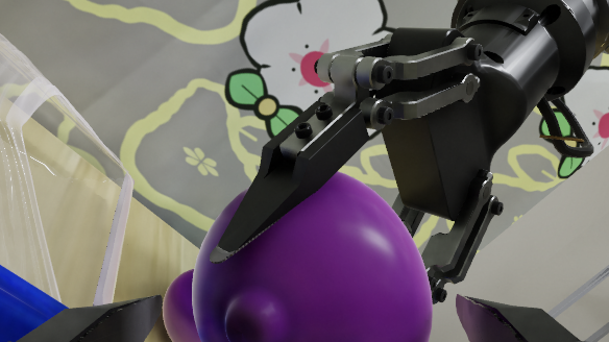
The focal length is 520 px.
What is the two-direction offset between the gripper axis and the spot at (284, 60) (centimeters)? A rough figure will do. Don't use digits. Left: four centimetres and up: thirteen centimetres
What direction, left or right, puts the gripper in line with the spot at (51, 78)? Left
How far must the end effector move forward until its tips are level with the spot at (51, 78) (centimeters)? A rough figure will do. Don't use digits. Thirty-four centimetres
